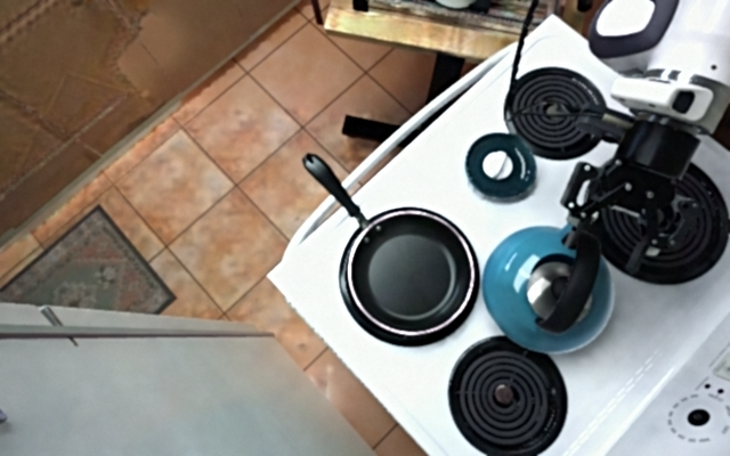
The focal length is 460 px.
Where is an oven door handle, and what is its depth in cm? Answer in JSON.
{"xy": [435, 106], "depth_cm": 95.6}
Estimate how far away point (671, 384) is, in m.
0.63
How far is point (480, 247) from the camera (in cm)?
81.0
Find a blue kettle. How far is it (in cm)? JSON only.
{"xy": [512, 253], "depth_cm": 71.6}
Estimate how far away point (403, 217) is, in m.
0.79
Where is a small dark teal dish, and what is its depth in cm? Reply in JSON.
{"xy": [518, 155], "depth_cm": 84.2}
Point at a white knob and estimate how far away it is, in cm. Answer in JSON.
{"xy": [493, 168], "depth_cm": 83.0}
